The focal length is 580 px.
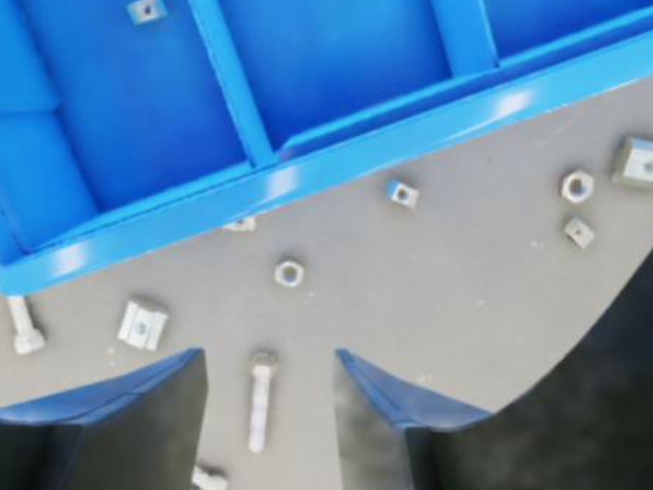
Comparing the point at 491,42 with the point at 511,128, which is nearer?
the point at 491,42

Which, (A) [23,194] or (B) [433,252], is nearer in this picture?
(A) [23,194]

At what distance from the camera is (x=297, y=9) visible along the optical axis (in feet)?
0.759

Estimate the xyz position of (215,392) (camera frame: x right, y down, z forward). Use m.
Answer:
(-0.055, 0.072, 0.278)

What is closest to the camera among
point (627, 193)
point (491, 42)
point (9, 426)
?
point (9, 426)

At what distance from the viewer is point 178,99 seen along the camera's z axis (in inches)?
9.42

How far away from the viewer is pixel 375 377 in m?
0.097

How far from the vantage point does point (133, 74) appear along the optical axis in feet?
0.777

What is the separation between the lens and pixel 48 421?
0.056m

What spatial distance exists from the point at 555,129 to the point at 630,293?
24.3cm

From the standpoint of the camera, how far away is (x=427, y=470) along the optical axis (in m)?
0.056

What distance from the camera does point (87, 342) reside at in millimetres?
272

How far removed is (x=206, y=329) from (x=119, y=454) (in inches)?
8.06

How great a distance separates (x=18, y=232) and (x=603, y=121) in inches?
9.12

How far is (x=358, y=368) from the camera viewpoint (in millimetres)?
107

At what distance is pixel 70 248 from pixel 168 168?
83 mm

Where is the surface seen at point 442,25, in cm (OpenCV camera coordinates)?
(4.5, -8.5, 22.7)

